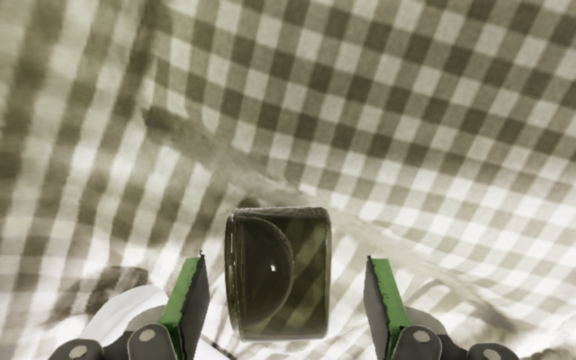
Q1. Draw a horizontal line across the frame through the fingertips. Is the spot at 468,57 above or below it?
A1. above

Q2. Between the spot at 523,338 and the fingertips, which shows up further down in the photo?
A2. the spot at 523,338

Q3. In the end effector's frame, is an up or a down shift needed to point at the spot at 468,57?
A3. up

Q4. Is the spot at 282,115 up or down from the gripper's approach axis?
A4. up

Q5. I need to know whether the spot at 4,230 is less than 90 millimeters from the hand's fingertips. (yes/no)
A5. no

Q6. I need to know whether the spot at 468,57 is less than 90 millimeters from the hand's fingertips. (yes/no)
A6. no

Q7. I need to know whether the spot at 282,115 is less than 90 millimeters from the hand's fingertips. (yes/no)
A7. yes

